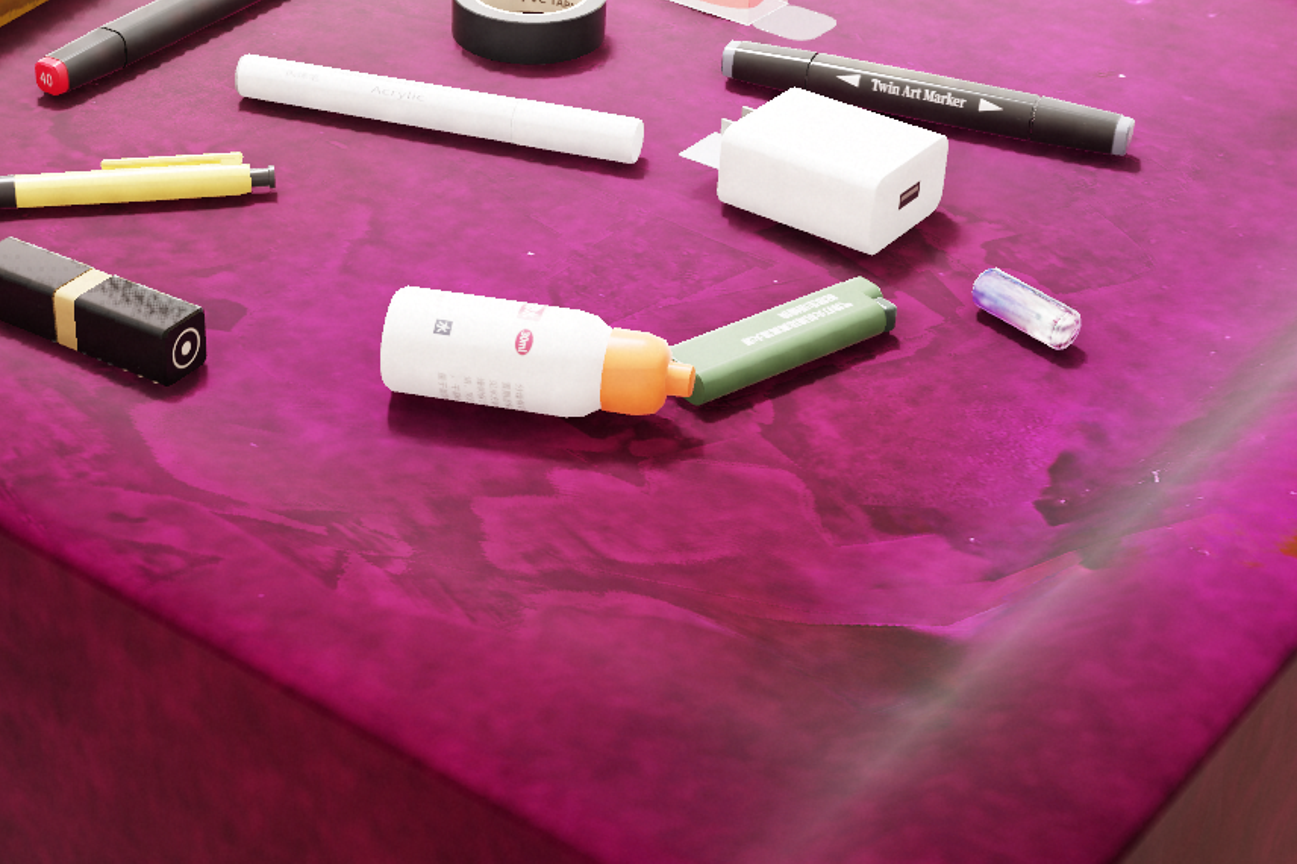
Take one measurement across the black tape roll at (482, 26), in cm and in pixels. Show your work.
True size: about 5.7 cm
Edge pixels: (451, 13), (605, 13)
Apparent size = 605 - 451 = 154 px
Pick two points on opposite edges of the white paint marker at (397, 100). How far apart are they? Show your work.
True size: about 10.3 cm
Edge pixels: (235, 74), (512, 120)
Apparent size = sqrt((512 - 235)^2 + (120 - 74)^2) = 281 px
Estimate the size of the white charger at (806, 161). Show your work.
True size: about 7.6 cm
Edge pixels: (721, 133), (937, 205)
Apparent size = sqrt((937 - 721)^2 + (205 - 133)^2) = 228 px
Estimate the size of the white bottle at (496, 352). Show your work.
True size: about 6.3 cm
Edge pixels: (382, 336), (602, 368)
Apparent size = sqrt((602 - 382)^2 + (368 - 336)^2) = 222 px
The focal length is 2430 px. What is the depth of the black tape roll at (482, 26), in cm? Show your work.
Depth = focal length * true size / apparent size = 2430 * 5.7 / 154 = 89.9 cm
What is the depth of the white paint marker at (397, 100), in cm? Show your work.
Depth = focal length * true size / apparent size = 2430 * 10.3 / 281 = 89.1 cm
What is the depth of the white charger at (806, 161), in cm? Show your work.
Depth = focal length * true size / apparent size = 2430 * 7.6 / 228 = 81.0 cm
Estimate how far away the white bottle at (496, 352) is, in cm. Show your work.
Depth = focal length * true size / apparent size = 2430 * 6.3 / 222 = 69.0 cm
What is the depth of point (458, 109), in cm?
83.5
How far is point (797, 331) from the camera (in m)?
0.714
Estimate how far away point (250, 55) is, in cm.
86.1
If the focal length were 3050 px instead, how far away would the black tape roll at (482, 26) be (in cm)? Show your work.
Depth = focal length * true size / apparent size = 3050 * 5.7 / 154 = 112.9 cm
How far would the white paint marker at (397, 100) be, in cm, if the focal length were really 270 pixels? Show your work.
Depth = focal length * true size / apparent size = 270 * 10.3 / 281 = 9.9 cm
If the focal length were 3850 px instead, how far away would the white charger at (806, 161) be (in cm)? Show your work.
Depth = focal length * true size / apparent size = 3850 * 7.6 / 228 = 128.3 cm
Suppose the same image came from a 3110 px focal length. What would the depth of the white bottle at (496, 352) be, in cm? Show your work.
Depth = focal length * true size / apparent size = 3110 * 6.3 / 222 = 88.3 cm
